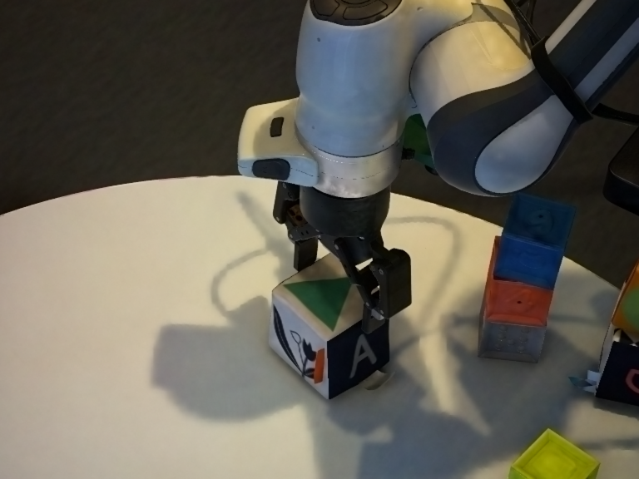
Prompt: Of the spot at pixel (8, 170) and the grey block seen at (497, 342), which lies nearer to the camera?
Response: the grey block seen at (497, 342)

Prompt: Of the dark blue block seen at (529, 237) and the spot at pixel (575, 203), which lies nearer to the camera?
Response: the dark blue block seen at (529, 237)

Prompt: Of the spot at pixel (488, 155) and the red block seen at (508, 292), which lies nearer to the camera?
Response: the spot at pixel (488, 155)

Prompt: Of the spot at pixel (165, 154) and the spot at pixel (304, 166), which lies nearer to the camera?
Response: the spot at pixel (304, 166)

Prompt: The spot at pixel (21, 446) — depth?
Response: 1.58 metres

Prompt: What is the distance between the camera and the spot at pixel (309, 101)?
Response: 1.41 metres

